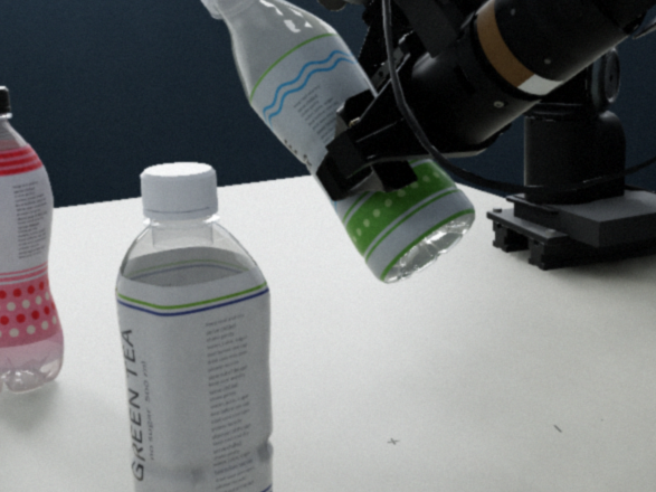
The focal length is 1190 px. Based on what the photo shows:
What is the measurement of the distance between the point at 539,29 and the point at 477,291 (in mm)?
521

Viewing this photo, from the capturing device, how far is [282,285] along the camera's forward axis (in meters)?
1.09

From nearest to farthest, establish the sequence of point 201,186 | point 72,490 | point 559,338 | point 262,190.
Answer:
1. point 201,186
2. point 72,490
3. point 559,338
4. point 262,190

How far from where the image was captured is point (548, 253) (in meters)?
1.11

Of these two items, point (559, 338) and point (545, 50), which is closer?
point (545, 50)

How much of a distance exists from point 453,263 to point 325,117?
0.48m

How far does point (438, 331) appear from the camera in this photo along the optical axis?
0.96 meters

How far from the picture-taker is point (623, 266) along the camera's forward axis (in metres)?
1.12

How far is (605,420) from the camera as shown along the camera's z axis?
774 mm

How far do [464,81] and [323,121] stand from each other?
0.12 meters

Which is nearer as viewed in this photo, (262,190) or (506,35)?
(506,35)

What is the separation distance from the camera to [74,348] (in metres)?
0.95

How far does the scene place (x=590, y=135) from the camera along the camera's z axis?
43.93 inches

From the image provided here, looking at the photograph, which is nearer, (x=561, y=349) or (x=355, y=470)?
(x=355, y=470)

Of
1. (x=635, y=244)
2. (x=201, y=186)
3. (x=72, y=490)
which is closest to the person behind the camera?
(x=201, y=186)

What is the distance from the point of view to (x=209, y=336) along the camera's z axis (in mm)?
473

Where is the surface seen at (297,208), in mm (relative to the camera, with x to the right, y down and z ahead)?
(-35, -43, 1391)

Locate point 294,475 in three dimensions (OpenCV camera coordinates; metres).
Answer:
(-0.020, 0.138, 0.713)

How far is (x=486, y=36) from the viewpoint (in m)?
0.58

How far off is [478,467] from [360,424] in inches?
3.93

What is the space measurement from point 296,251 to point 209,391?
731 millimetres

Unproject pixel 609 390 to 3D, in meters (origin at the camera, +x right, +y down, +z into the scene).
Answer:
(0.197, 0.101, 0.823)

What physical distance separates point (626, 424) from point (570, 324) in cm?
20.1
